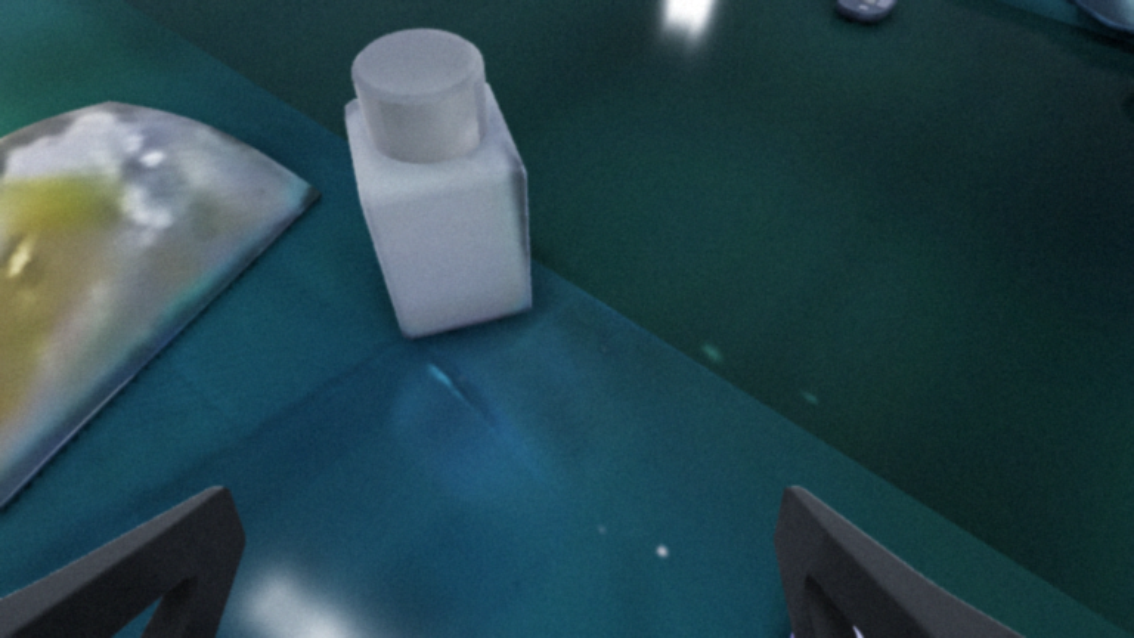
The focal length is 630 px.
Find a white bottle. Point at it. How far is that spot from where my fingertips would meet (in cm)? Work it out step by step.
Where the fingertips would meet: pixel (508, 512), depth ≈ 11.6 cm
White bottle: pixel (417, 229), depth ≈ 21.4 cm
Ahead = object depth - fingertip depth = 21.4 - 11.6 = 9.8 cm
Right of the fingertips ≈ -4.0 cm
Down from the fingertips ≈ -6.6 cm
Distance = √(ahead² + right² + down²) = √(9.8² + (-4.0)² + (-6.6)²) = 12.5 cm
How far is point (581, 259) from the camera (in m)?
0.29
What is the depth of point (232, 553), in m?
0.11
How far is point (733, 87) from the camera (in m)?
0.38
